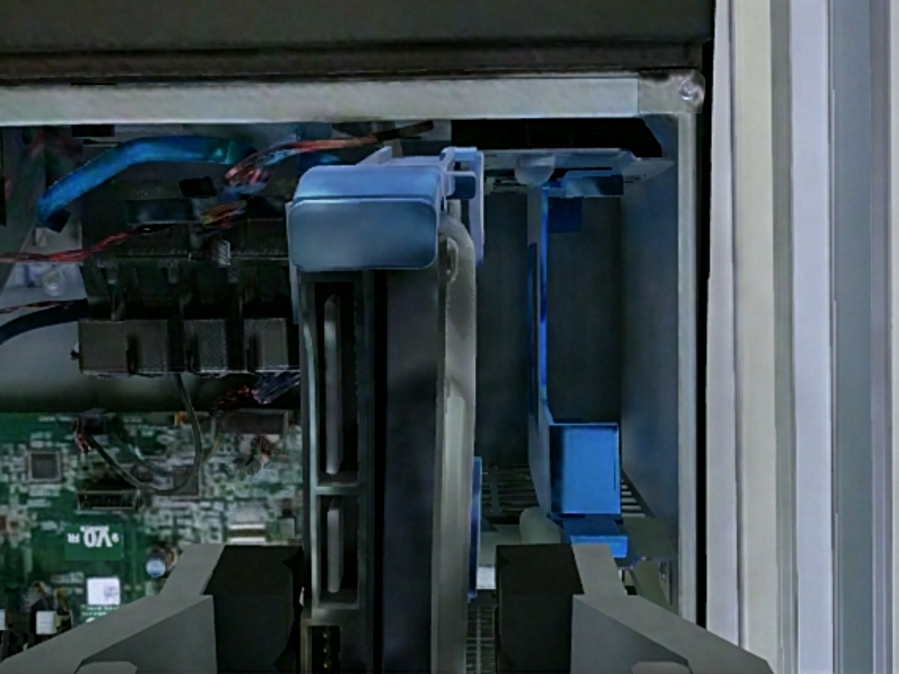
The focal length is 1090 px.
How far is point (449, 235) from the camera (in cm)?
14.6
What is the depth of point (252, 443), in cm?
44.5
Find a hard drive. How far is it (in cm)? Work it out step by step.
Pixel: (413, 488)
Opposite edges: (300, 410), (475, 410)
Apparent size = 475 − 300 = 175 px
Physical size ≈ 2.1 cm
Distance = focal length × physical size / apparent size = 1090 × 2.1 / 175 = 13.1 cm
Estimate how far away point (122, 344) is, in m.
0.367
